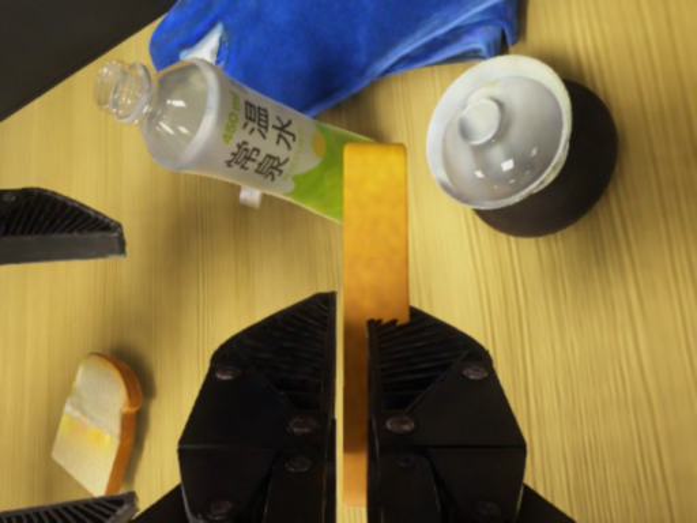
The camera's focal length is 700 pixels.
In this image, is the bread slice near column 380, row 181 over 0.3m away from the camera? Return a boolean. Answer: false
the depth at the water bottle near column 176, row 125? Answer: 0.362m
Of the two, the white teacup lid near column 494, row 119 and pixel column 466, row 10, which is closest to the camera? Answer: the white teacup lid near column 494, row 119
How far from the camera would you say pixel column 106, row 376 is? Answer: 0.625m
depth from camera for pixel column 688, row 36 Answer: 0.388m
distance camera pixel column 22, row 195 Answer: 0.299m
Ranking pixel column 537, row 266 and pixel column 413, row 168 by distance from the camera, which comes out farther? Answer: pixel column 413, row 168
